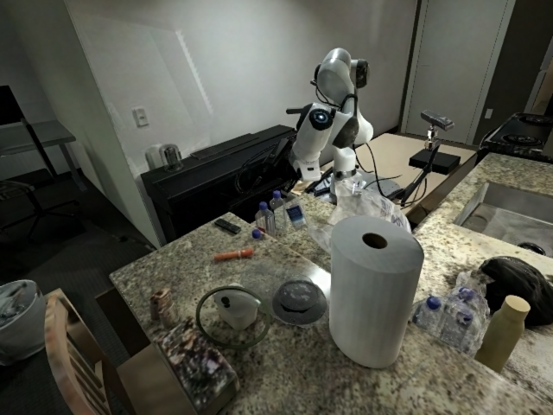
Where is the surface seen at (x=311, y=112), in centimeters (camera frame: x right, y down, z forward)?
(9.5, -25.7, 77.6)

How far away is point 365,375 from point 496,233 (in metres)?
1.17

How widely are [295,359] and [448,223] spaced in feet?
3.03

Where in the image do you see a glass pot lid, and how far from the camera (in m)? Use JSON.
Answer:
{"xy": [242, 322], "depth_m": 0.650}

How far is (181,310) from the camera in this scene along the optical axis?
78.5 cm

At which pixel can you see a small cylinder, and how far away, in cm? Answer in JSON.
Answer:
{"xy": [170, 309], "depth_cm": 72.1}

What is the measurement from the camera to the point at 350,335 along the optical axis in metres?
0.59

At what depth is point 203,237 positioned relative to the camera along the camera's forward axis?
1058 millimetres

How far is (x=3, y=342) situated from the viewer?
1624 mm

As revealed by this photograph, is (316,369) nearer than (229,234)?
Yes

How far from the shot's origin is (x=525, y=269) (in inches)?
32.48

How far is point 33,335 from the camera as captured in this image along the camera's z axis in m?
1.73

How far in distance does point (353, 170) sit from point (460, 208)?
510 millimetres

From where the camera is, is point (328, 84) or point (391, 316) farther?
point (328, 84)

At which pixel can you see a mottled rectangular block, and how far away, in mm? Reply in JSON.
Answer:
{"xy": [203, 390], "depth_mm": 552}

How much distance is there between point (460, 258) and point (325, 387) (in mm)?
741

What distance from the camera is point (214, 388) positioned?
0.55 metres

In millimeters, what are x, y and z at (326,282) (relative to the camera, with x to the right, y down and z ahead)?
(144, 217, 831)

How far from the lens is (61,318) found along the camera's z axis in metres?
0.72

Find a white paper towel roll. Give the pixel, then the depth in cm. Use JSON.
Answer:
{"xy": [395, 262], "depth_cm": 48.1}
